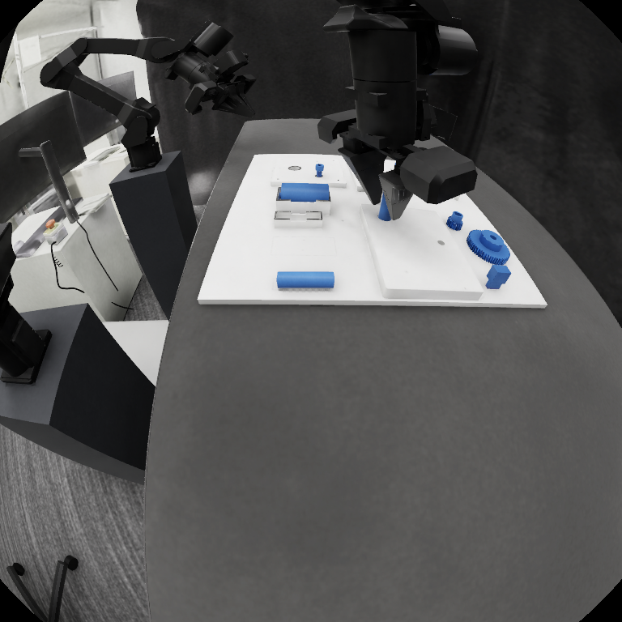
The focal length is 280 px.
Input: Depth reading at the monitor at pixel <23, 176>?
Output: 614 mm
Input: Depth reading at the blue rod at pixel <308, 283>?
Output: 242 mm
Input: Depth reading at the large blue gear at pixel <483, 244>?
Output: 300 mm
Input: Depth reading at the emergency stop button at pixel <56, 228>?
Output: 668 mm
